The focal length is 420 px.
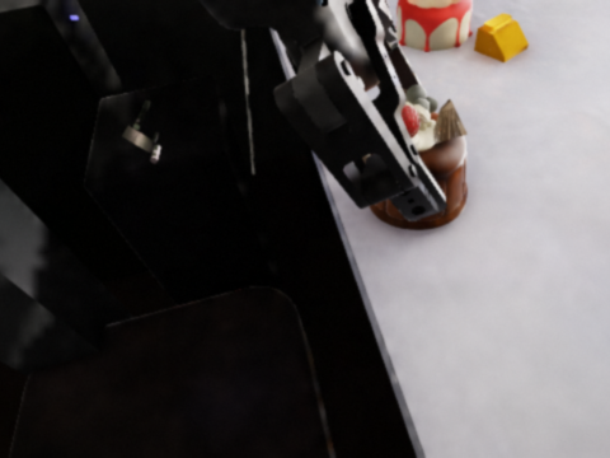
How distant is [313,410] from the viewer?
0.689 metres

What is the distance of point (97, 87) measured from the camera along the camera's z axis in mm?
850

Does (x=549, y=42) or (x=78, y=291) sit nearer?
(x=549, y=42)

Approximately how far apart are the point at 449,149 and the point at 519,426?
0.132m

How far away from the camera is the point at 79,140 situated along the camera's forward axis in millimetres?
896

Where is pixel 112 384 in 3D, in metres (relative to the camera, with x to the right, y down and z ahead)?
(-0.333, 0.272, 0.772)

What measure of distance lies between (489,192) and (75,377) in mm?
803

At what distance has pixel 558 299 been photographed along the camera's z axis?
201mm

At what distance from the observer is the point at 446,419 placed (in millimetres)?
176

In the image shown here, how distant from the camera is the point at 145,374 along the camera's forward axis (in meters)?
0.774

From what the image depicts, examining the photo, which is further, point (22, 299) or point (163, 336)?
point (163, 336)

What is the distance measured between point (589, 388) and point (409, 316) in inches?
3.26

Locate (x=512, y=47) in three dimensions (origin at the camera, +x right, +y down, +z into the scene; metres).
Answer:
(0.173, -0.151, 0.338)

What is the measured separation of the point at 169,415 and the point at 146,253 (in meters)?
0.284

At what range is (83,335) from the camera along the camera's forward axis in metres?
0.776

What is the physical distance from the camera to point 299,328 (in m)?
0.792

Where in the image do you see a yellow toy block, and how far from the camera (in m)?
[503,32], 0.336 m
